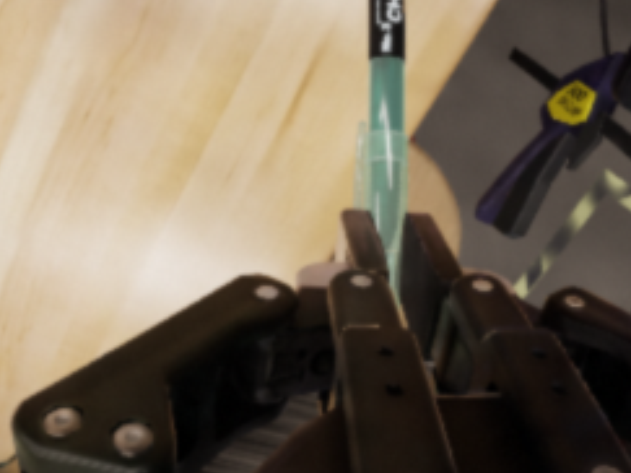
### For the log: distance between point (131,152) and point (258,419)? Report lengths in cm. Tell me briefly.
Roughly 26.8 centimeters.

### Say the depth of point (499,209). Report lengths in cm. Tell me briefly.
Close to 57.9 centimeters.

### Please compare point (131,152) and point (492,432) and say which is nearer to the camera. Tell me briefly.
Going with point (492,432).

